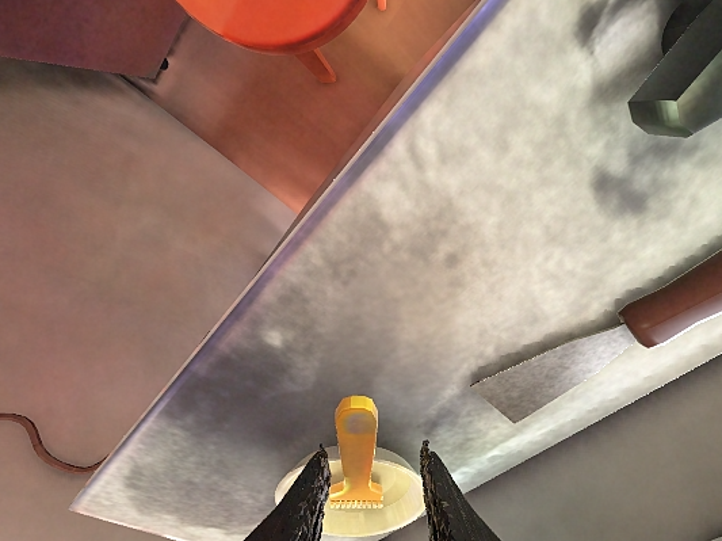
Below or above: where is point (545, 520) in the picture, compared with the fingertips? below
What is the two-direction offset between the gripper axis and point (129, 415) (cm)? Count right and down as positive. [-24.0, 10.8]
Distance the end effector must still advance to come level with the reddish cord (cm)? 7.5
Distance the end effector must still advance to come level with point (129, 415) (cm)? 13.8
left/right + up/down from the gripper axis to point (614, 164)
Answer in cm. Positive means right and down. [7.8, -11.3]
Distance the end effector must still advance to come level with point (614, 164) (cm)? 1.0
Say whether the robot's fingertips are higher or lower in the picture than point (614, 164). lower
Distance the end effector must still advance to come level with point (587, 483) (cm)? 2.0
